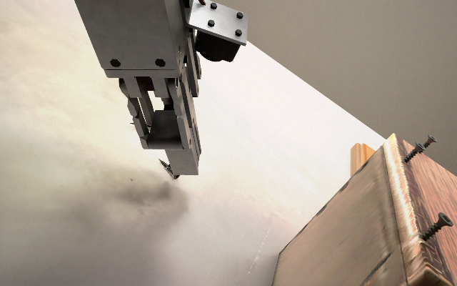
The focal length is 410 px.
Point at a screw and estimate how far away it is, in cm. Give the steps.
Location: (439, 224)
Edge pixels: (424, 240), (447, 217)
Apparent size = √((447 − 424)² + (240 − 217)²) = 33 px
Real size ≈ 1.5 cm
Distance from the camera = focal length × real size / apparent size = 410 × 1.5 / 33 = 18.6 cm
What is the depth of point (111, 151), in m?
0.35
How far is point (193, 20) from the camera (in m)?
0.22
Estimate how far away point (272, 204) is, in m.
0.42
